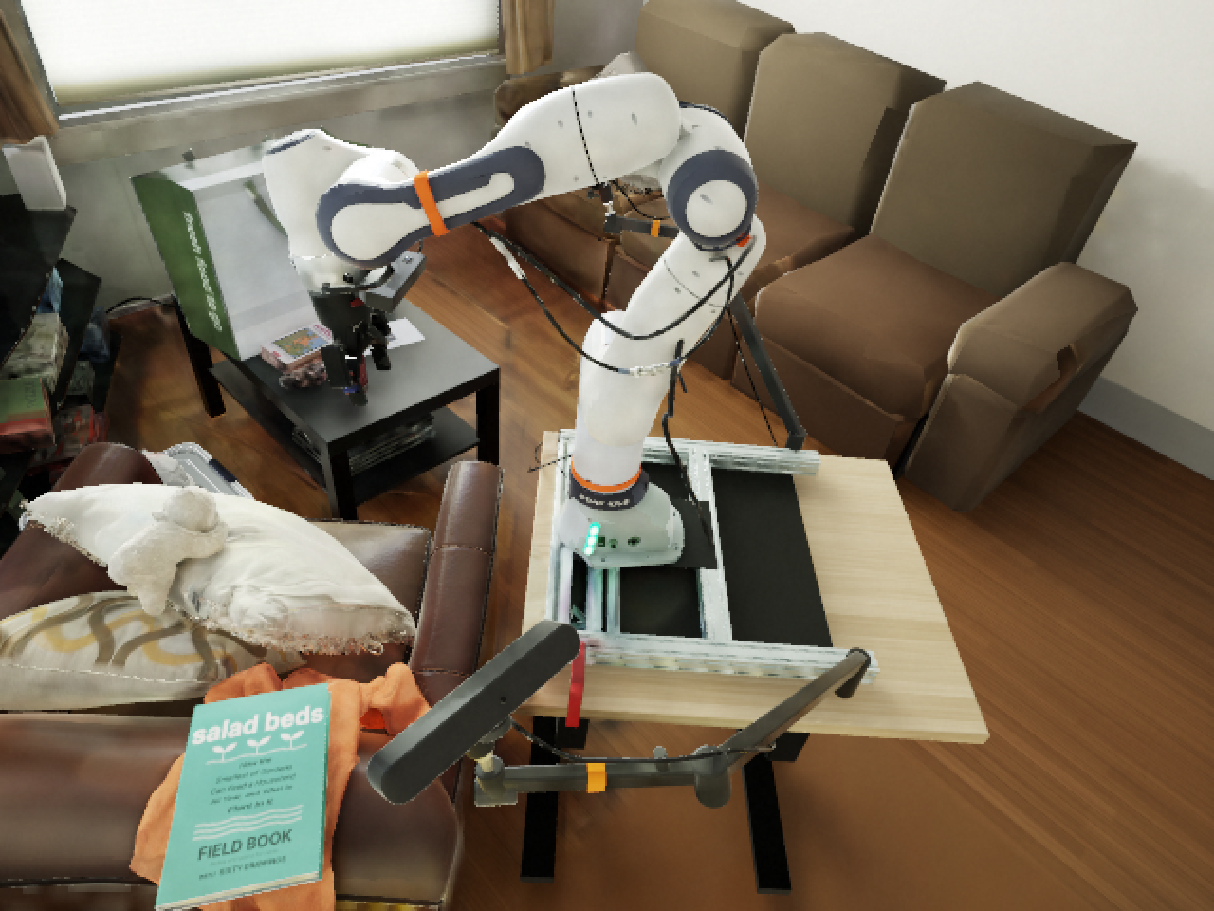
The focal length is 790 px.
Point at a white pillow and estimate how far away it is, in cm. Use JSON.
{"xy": [270, 583], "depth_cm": 114.4}
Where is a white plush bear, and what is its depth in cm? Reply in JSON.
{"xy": [143, 577], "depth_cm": 110.4}
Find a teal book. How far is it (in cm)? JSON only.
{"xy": [239, 832], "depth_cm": 86.0}
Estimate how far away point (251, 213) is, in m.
1.997
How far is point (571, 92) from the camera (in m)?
0.881
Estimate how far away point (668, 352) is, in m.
1.070
